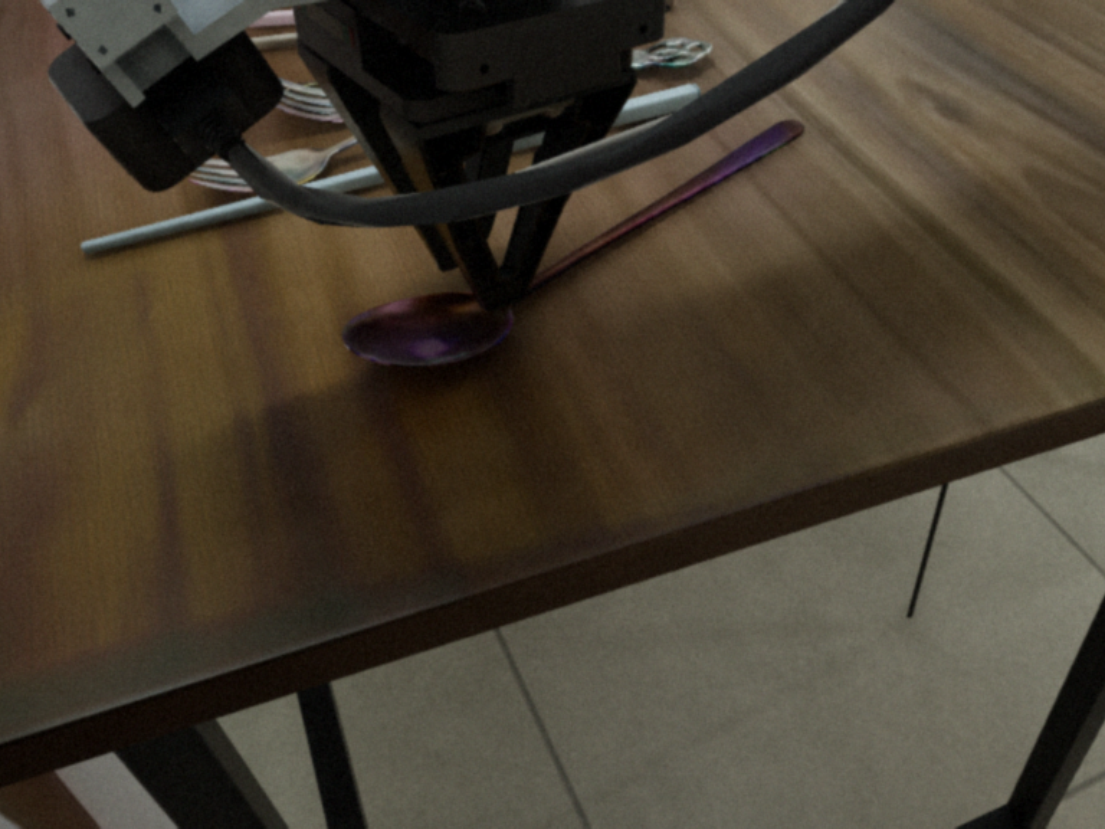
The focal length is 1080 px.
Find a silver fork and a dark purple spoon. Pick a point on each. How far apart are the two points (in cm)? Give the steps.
Silver fork: at (639, 59), depth ≈ 44.6 cm
Dark purple spoon: at (402, 337), depth ≈ 33.2 cm
Difference in the image plane ≈ 14.5 cm
Depth difference = 44.6 - 33.2 = 11.4 cm
Distance = √(difference in the image plane² + depth difference²) = √(14.5² + 11.4²) = 18.4 cm
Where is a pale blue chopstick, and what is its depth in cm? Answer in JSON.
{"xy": [156, 230], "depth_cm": 38.6}
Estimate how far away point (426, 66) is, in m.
0.27
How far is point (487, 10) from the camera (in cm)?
24.4
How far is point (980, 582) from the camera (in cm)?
113.8
